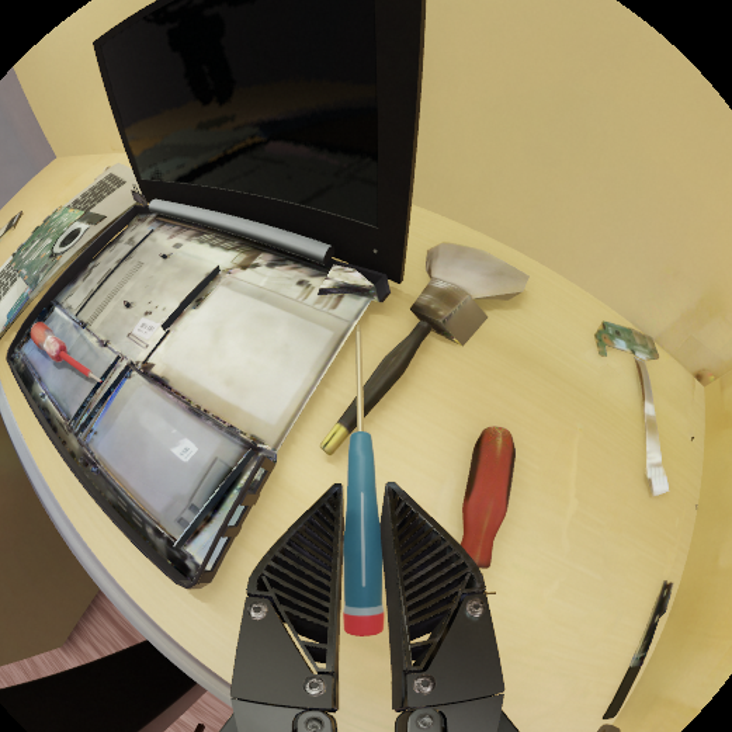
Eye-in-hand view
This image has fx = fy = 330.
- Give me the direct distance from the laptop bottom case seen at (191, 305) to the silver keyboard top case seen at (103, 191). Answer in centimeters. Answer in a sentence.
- In the real scene, the laptop bottom case seen at (191, 305) and the silver keyboard top case seen at (103, 191) are separated by 37.8 cm, point to point.
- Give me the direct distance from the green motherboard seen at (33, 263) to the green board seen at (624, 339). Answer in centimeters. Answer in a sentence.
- In the real scene, the green motherboard seen at (33, 263) and the green board seen at (624, 339) are separated by 72.9 cm, point to point.
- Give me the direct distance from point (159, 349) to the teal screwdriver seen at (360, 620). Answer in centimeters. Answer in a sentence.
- In the real scene, point (159, 349) and the teal screwdriver seen at (360, 620) are separated by 22.6 cm, point to point.
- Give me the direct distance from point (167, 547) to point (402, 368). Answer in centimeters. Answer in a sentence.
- In the real scene, point (167, 547) and point (402, 368) are separated by 18.3 cm, point to point.
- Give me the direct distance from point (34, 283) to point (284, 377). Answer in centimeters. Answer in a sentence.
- In the real scene, point (34, 283) and point (284, 377) are separated by 39.1 cm, point to point.
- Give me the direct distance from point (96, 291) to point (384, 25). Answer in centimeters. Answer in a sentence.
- In the real scene, point (96, 291) and point (384, 25) are separated by 33.6 cm, point to point.
